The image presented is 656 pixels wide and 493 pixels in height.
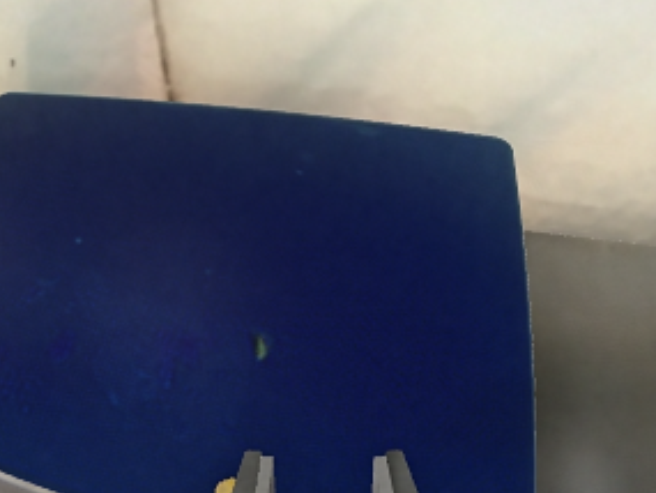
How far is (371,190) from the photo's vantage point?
0.868 ft

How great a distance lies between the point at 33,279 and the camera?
22.6 centimetres

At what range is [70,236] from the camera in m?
0.242

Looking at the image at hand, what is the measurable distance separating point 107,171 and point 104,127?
38 millimetres

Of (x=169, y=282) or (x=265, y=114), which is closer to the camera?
(x=169, y=282)

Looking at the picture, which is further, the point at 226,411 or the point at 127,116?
the point at 127,116

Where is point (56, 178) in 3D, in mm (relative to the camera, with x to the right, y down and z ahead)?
(-140, -33, 266)

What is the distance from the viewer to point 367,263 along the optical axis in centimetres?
23.7

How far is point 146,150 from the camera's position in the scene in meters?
0.280

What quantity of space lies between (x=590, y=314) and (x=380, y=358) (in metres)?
0.215

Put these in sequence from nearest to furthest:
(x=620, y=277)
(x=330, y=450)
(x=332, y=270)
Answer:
(x=330, y=450) < (x=332, y=270) < (x=620, y=277)

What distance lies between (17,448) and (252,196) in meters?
0.151

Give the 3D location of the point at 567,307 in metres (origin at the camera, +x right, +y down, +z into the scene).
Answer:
(0.162, 0.043, 0.358)

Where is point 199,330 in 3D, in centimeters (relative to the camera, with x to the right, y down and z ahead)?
(-5.0, 3.3, 21.4)

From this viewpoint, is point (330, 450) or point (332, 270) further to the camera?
point (332, 270)

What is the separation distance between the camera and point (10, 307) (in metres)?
0.216

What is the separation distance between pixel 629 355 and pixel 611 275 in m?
0.067

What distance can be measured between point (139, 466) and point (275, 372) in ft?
0.198

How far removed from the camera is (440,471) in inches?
7.11

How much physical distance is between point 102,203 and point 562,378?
283 mm

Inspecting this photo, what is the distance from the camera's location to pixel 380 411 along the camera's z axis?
19.5 centimetres

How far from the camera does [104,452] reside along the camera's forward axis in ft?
0.591

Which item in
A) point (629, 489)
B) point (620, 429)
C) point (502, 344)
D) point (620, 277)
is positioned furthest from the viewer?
point (620, 277)
